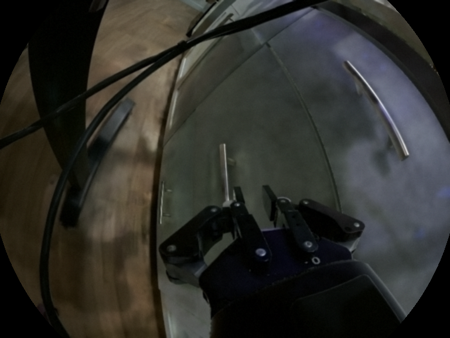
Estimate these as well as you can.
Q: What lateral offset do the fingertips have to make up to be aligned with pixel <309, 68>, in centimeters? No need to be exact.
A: right 11 cm
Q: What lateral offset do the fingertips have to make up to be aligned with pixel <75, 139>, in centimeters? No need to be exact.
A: left 33 cm
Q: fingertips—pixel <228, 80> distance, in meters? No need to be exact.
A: 0.34 m
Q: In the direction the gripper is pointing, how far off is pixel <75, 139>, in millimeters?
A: 87 mm
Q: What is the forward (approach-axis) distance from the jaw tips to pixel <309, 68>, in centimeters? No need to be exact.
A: 8 cm
